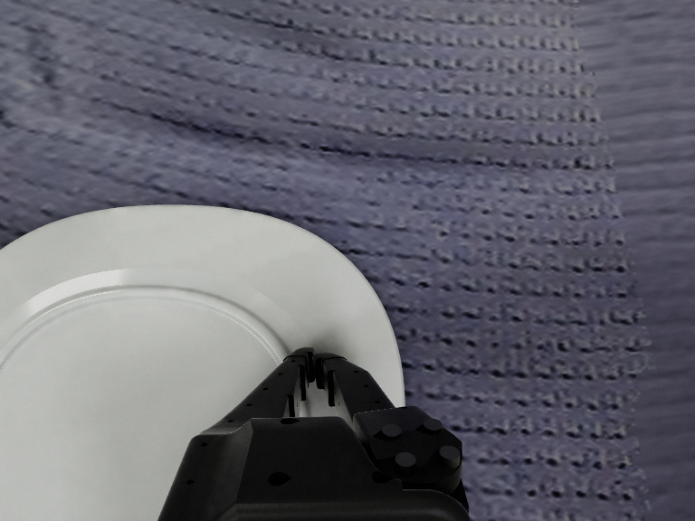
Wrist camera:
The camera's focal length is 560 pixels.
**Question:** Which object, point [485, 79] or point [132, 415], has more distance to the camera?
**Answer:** point [485, 79]

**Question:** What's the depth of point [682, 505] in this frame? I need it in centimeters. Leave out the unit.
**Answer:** 21.6

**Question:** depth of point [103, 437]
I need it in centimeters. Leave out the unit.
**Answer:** 20.2

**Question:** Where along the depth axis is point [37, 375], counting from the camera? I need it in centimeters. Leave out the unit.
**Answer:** 20.5

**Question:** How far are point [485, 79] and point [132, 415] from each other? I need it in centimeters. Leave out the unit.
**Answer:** 19.8

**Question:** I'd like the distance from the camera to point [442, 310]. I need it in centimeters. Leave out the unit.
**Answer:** 22.8

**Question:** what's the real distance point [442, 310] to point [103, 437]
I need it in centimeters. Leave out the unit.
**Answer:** 13.7

